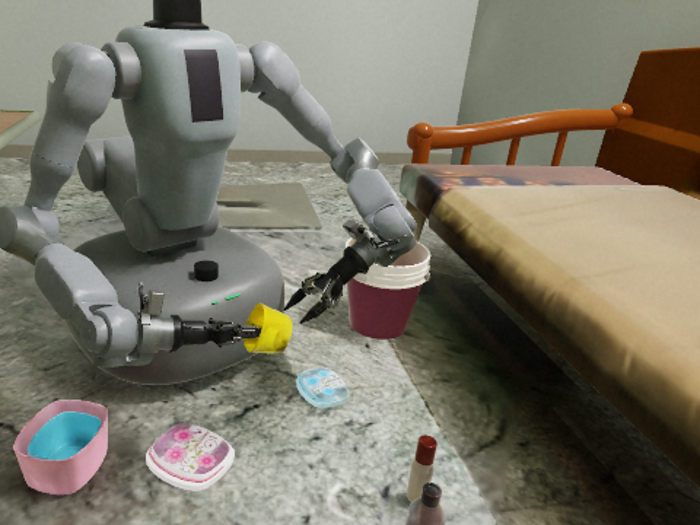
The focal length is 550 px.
- what depth is the pink plastic container @ 80,471 at
(Unit: centimetres) Return JSON.
- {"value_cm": 103.2}
- What is the distance between the yellow container @ 276,334 and the pink floral lid @ 200,464, measured point to point in centimetres? Return JSON.
- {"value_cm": 31.0}
- farther from camera: the spot at pixel 131,164 or the yellow container @ 276,334? Return JSON.
- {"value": "spot at pixel 131,164"}
- Give me the range from the camera to the pink floral lid @ 200,464. (Unit: centimetres) Return JSON.
- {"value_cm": 111.6}
- is the spot at pixel 57,133 behind the spot at pixel 254,296 depth-wise
Return JSON.
- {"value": false}
- If I'm looking through this camera, how far away is the spot at pixel 355,292 in centimetres? Return JSON.
- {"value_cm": 162.9}
- How far is the spot at pixel 137,121 from me, looking through this camera in centimetres? Return JSON.
- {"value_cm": 116.7}
